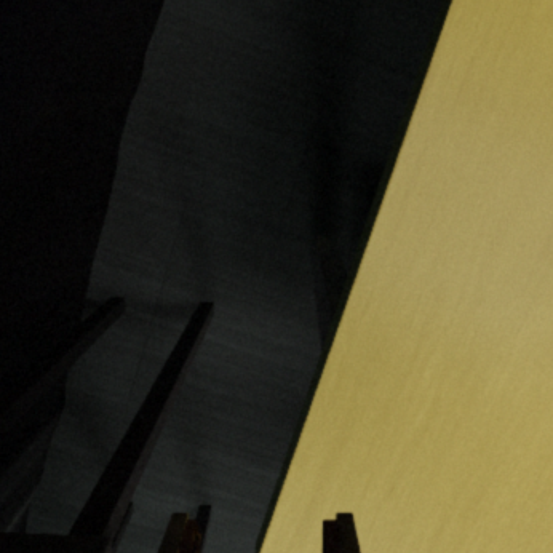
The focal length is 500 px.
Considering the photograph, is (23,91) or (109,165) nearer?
(23,91)

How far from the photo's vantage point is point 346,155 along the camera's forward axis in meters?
0.991

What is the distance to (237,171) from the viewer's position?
3.305ft

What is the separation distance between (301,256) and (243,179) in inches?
7.70

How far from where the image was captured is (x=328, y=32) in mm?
934

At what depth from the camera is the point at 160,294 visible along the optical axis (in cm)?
108.2

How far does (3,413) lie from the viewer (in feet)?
2.084

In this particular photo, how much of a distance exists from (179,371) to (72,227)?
0.332 metres

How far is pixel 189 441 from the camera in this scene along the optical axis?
117.6 cm

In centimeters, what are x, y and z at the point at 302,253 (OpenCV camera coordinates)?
(5.6, -4.8, 104.7)

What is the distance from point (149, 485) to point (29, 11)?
3.365 ft

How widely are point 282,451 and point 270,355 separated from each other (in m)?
0.246

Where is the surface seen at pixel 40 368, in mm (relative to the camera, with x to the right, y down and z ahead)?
(-347, 136, 754)

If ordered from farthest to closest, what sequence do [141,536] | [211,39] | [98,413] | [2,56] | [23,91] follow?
1. [141,536]
2. [98,413]
3. [211,39]
4. [23,91]
5. [2,56]

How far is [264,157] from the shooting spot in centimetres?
99.8

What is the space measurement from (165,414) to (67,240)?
38.8 cm

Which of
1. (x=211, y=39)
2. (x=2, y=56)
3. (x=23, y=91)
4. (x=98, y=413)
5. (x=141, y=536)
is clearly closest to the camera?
(x=2, y=56)

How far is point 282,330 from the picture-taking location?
1.094 m

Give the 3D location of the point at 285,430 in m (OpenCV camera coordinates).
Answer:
(0.022, 0.358, 1.160)

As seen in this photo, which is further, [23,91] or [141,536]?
[141,536]

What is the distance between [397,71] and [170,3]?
0.436 metres

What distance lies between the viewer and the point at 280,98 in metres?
0.968
